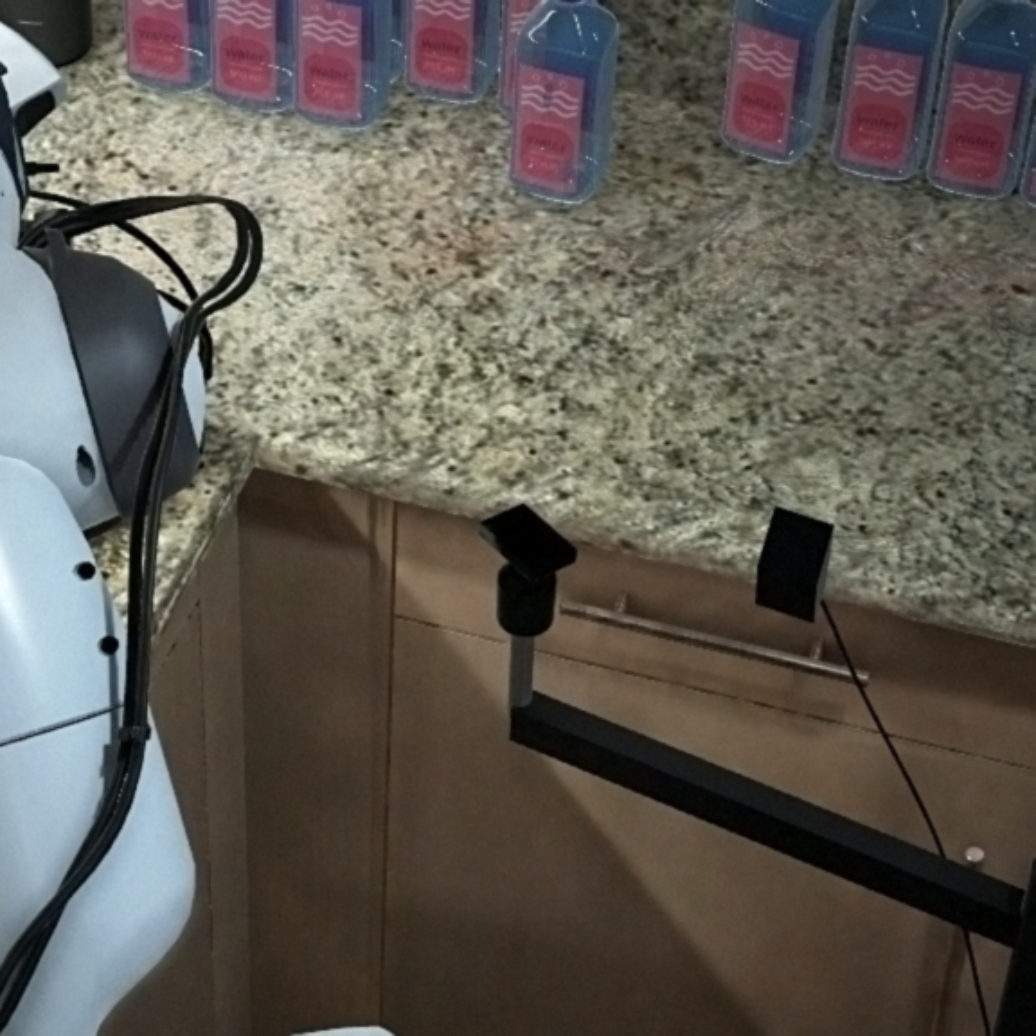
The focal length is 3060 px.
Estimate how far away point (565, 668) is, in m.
2.05
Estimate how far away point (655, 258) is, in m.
2.11
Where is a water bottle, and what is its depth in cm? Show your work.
Position in the image: (565, 67)
Edges: (513, 96), (613, 104)
Size in the image = √((613 - 513)² + (104 - 96)²) = 100 px
Physical size ≈ 7.2 cm
Distance = focal length · physical size / size in the image = 3060 · 7.2 / 100 = 220.3 cm
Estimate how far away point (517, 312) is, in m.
2.07
